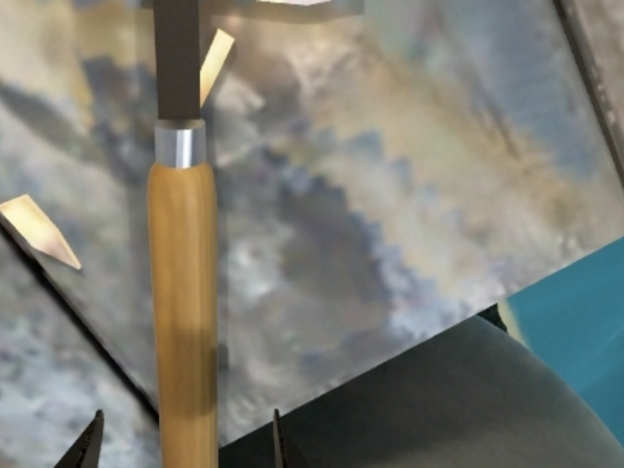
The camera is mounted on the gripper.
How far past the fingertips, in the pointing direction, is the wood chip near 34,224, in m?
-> 0.014 m.
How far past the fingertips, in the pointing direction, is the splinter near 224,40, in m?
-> 0.014 m.
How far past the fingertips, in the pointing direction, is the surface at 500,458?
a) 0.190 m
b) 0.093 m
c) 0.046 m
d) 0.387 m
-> b)
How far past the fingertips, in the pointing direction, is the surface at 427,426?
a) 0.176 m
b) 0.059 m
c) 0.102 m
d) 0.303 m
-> c)
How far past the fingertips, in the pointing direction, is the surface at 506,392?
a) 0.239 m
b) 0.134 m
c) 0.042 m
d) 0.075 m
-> b)
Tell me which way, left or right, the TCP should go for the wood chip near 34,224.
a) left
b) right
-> a)
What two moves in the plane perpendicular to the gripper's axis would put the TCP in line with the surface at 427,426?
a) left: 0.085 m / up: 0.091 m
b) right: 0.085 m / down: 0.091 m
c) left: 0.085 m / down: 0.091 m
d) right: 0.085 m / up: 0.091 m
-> b)
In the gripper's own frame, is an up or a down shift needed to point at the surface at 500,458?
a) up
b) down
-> b)
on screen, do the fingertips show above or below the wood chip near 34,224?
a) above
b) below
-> b)
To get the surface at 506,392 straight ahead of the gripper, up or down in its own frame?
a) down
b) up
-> a)
